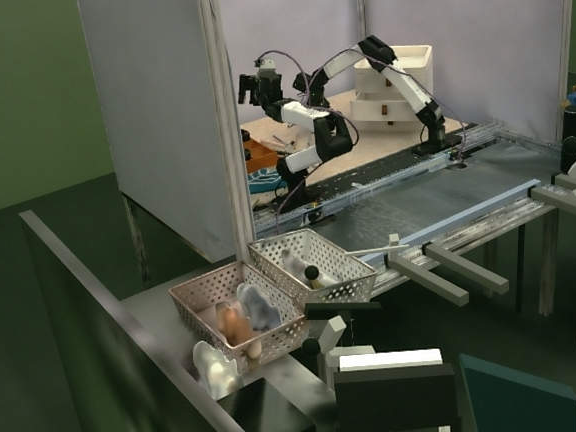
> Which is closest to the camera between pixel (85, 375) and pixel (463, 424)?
pixel (85, 375)
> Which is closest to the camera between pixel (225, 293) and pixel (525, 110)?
pixel (225, 293)
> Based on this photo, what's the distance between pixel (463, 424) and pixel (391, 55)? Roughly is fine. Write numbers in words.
one hundred thirty centimetres
